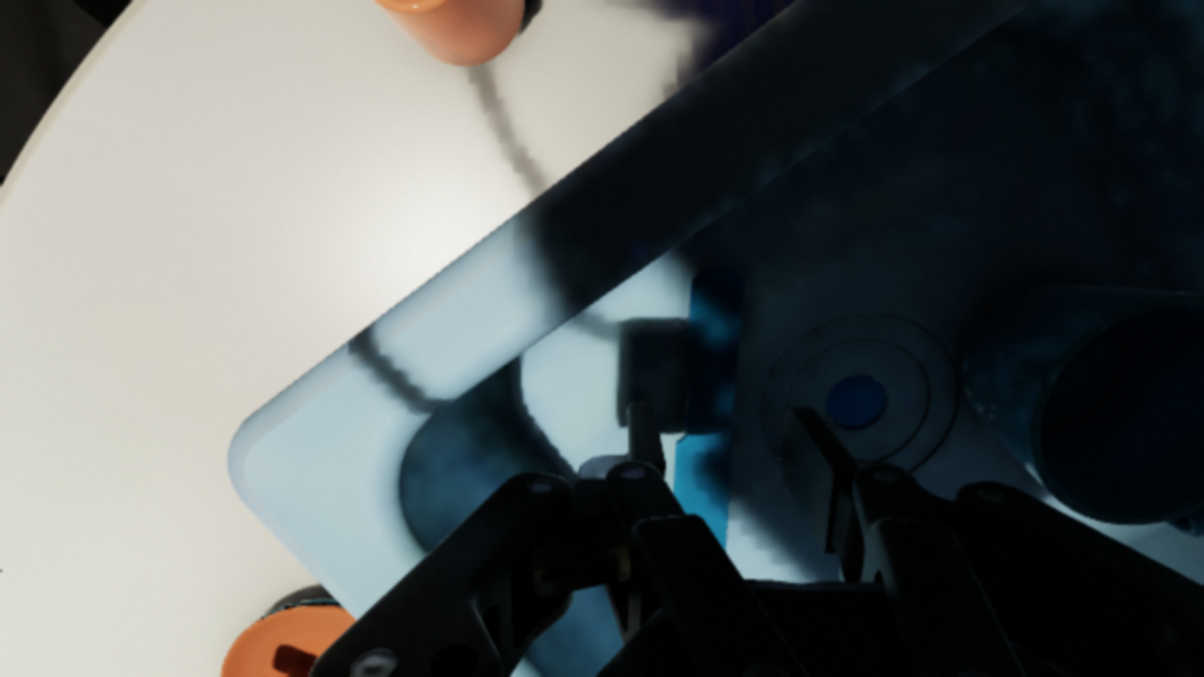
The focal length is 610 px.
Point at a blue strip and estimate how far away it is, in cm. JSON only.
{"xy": [706, 314], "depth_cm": 17.8}
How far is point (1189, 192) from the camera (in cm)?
14.8
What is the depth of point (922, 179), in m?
0.169
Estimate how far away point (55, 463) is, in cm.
24.7
